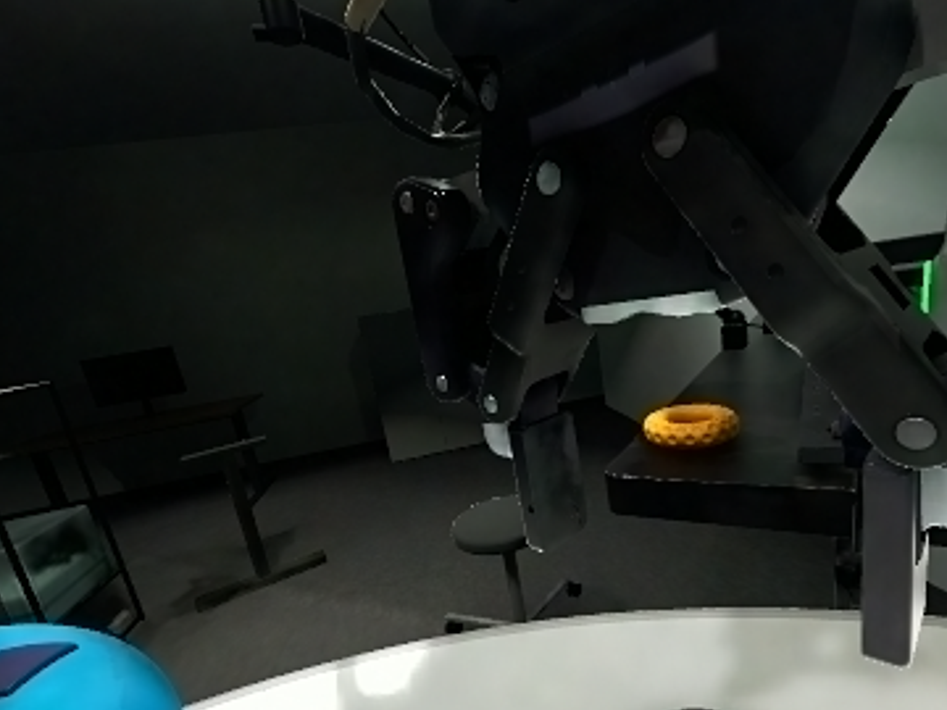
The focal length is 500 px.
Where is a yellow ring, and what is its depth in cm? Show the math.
Position in the image: (666, 427)
Edges: (645, 427), (739, 427)
Size in the image = 739 - 645 = 94 px
Actual size ≈ 8.3 cm
Distance from the camera = focal length × actual size / size in the image = 500 × 8.3 / 94 = 44.1 cm
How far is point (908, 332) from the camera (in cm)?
7.4
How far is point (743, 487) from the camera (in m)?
0.38
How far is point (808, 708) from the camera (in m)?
0.17
